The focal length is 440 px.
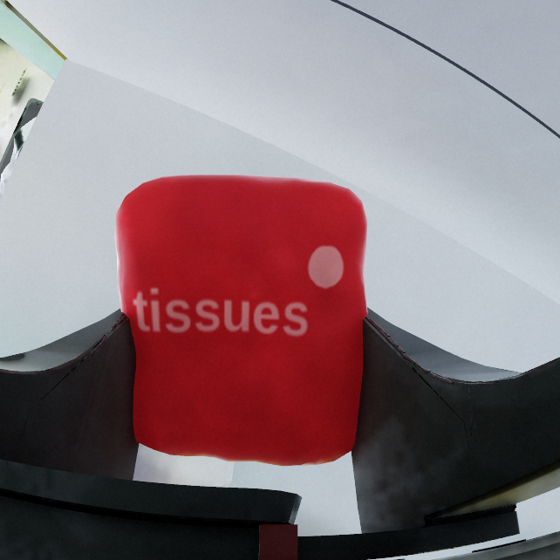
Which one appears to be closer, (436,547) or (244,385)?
(436,547)

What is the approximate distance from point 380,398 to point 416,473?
0.084 feet

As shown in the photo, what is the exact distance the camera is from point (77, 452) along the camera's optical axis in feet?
0.257

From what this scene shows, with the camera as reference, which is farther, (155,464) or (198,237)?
(155,464)

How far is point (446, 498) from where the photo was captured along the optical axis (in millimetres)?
66

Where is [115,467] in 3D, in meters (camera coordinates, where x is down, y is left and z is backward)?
(0.049, 0.041, -0.102)

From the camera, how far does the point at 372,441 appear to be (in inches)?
4.26

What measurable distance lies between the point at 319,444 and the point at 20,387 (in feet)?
0.283

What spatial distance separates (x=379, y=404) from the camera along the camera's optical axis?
104mm

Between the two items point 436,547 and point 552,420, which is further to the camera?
point 436,547

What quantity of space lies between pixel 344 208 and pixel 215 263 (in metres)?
0.037

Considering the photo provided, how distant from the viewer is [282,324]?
115 mm

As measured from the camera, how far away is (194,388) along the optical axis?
11.5 cm

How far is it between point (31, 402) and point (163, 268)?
0.176 ft

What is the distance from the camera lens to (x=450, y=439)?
0.220 feet

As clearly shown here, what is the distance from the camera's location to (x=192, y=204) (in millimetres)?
107

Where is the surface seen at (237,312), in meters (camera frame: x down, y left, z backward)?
(0.009, 0.011, -0.116)
